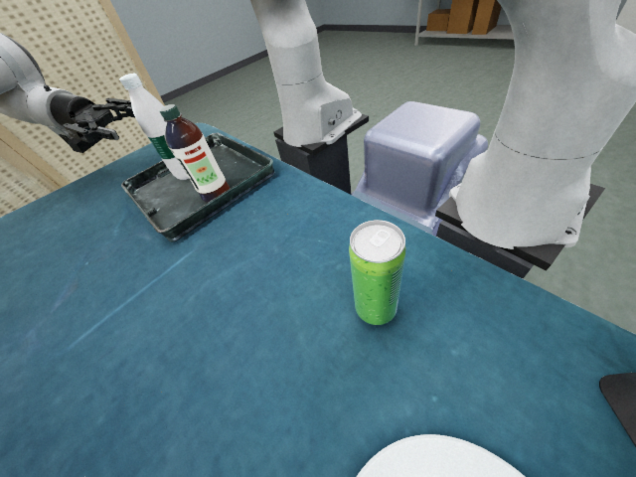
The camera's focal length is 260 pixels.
Q1. Now find how far the dark brown bottle at pixel (180, 140) is from the green can at pixel (386, 244). I need it in millimetres.
A1. Somewhere around 423mm.

Q2. Now find how far the black tray at pixel (169, 201) is from point (575, 44). I need it in millimetres.
A2. Somewhere around 688mm.

Q3. Now find how far point (46, 269) is from point (378, 430). I need it in millimetres.
A3. Somewhere around 670mm.

